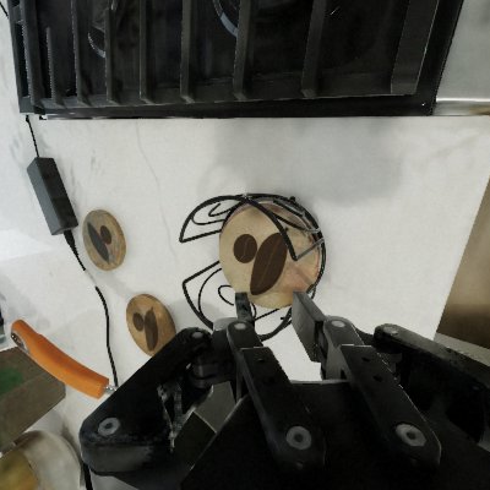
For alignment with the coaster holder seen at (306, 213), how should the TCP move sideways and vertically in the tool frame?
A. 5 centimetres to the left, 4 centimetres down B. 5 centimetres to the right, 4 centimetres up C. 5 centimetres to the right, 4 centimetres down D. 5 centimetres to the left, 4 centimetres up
B

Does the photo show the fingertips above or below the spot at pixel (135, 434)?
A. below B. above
B

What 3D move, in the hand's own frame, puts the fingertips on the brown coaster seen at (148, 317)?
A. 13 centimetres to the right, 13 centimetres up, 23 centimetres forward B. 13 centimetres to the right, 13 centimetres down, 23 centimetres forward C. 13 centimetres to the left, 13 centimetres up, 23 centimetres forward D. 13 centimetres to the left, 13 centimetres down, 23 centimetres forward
D

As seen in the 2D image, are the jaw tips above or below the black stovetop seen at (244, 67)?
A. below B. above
A

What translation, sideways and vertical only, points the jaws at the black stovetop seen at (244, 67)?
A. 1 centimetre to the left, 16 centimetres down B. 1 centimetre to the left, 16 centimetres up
B

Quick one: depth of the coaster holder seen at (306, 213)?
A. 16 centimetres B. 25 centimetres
B

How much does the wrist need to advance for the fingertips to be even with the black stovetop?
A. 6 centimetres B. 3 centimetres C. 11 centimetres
C

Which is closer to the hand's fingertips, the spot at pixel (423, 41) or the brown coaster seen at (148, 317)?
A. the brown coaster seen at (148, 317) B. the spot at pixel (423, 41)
B

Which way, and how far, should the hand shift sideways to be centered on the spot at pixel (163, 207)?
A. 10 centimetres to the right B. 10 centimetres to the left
B

